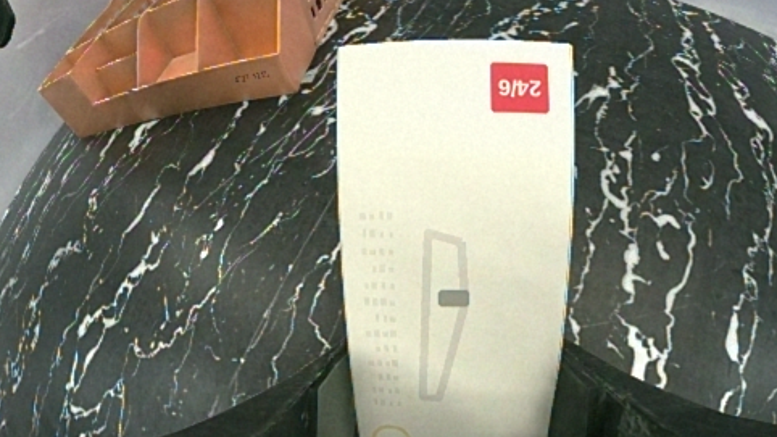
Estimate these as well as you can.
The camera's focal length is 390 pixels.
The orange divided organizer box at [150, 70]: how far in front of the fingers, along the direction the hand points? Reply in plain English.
25.5 centimeters from the fingertips.

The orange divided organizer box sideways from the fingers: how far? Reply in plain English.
For the orange divided organizer box: 28.1 centimeters to the left.

